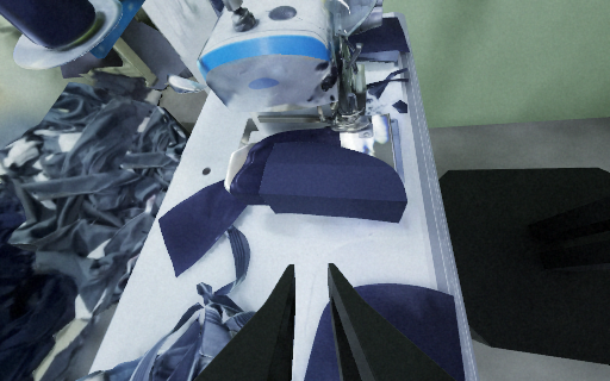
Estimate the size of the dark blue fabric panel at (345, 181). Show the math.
Physical size ~ 15.9 cm
Endpoints: (263, 175), (403, 186)
Size in the image = sqrt((403 - 263)**2 + (186 - 175)**2) = 140 px
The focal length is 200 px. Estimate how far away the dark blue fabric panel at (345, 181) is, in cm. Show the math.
Distance = focal length * physical size / size in the image = 200 * 15.9 / 140 = 22.7 cm
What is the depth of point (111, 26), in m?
0.220
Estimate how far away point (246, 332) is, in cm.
5.4
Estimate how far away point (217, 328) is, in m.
0.221
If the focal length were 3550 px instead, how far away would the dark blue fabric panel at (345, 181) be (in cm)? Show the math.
Distance = focal length * physical size / size in the image = 3550 * 15.9 / 140 = 403.2 cm
